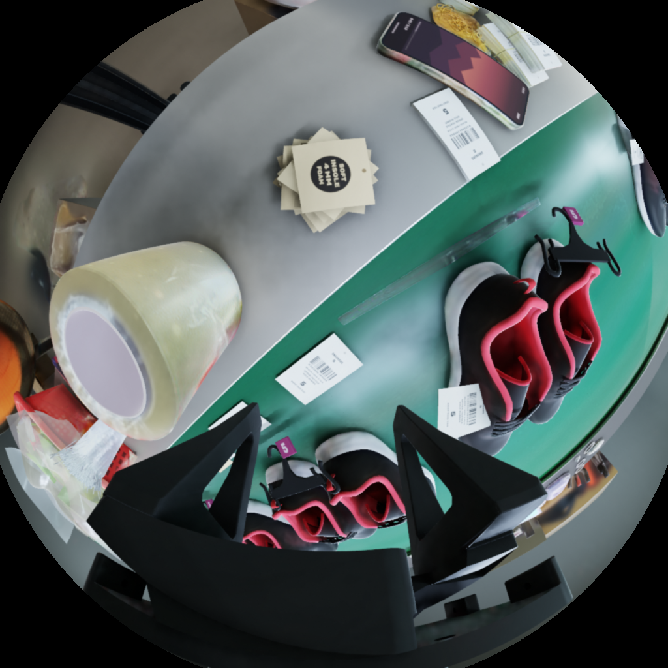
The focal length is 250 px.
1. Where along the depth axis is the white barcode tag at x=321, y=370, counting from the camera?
The camera is 9.7 inches from the white barcode tag at x=321, y=370.
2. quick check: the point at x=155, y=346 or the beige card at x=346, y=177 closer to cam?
The point at x=155, y=346 is closest.
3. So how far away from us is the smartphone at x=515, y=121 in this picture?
4.7 inches, roughly.
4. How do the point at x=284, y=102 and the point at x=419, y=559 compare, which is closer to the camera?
The point at x=419, y=559 is closer to the camera.
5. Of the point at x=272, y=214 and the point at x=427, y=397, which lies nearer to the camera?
The point at x=272, y=214 is closer to the camera.
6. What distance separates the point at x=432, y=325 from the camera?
9.3 inches or so.
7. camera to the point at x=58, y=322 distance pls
3.0 inches from the camera.
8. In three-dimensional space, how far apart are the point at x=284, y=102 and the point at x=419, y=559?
approx 11.2 inches
